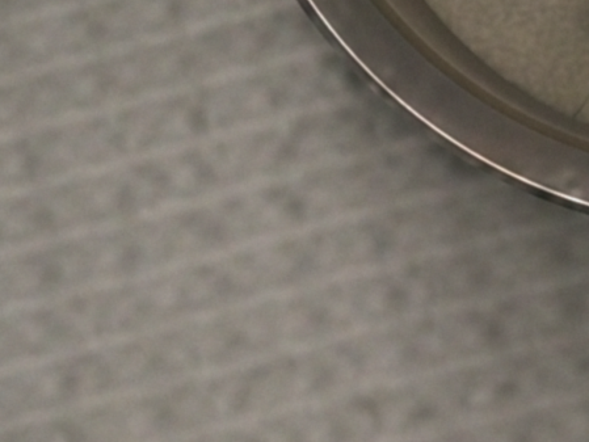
Prompt: Estimate the camera's range to the point at 99,340.
(A) 389mm
(B) 546mm
(C) 765mm
Response: (A)

Prompt: Estimate the camera's range to the point at 210,232.
(A) 391mm
(B) 673mm
Response: (A)

Prompt: Estimate the camera's range to the point at 96,398.
(A) 388mm
(B) 233mm
Response: (A)

Prompt: Estimate the camera's range to the point at 459,130.
(A) 226mm
(B) 548mm
(C) 351mm
Response: (C)

Prompt: Estimate the camera's range to the point at 121,46.
(A) 397mm
(B) 882mm
(C) 592mm
Response: (A)

Prompt: Estimate the camera's range to the point at 110,20.
(A) 877mm
(B) 398mm
(C) 1302mm
(D) 591mm
Response: (B)

